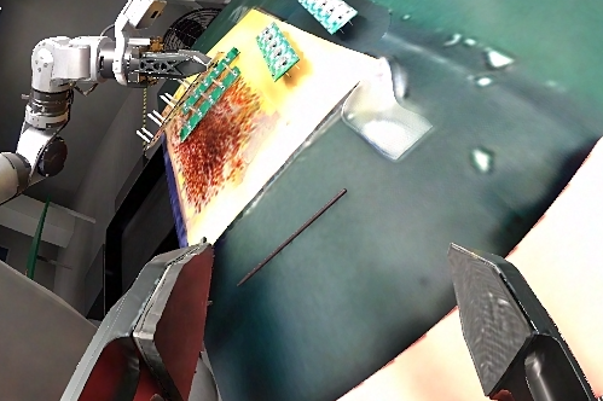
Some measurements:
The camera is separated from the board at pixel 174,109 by 35.2 cm.
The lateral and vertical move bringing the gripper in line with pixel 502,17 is 17.2 cm right and 11.4 cm up.
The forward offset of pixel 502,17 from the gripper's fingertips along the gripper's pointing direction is 20.0 cm.
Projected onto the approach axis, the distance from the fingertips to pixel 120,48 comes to 25.8 cm.
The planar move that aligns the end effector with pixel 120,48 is 22.1 cm left and 8.1 cm up.
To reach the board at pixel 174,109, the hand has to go left.
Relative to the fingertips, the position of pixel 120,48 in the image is higher.
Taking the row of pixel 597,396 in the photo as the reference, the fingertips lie above it.
